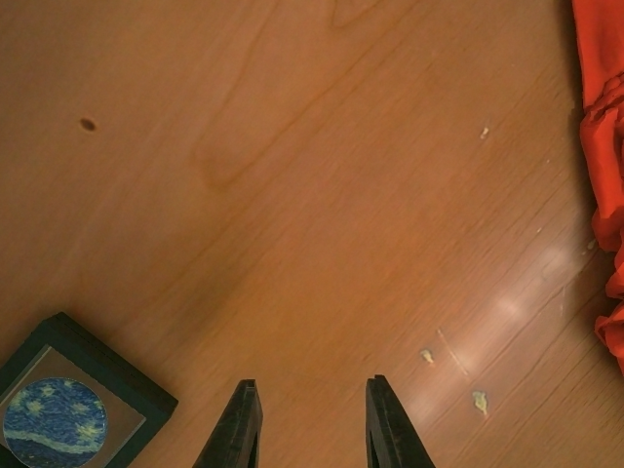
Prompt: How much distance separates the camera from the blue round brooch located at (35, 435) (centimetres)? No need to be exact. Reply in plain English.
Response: Depth: 16 centimetres.

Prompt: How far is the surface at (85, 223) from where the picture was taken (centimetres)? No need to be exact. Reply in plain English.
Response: That's 17 centimetres.

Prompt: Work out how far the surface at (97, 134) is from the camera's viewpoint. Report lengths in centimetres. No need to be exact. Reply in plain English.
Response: 16 centimetres or so.

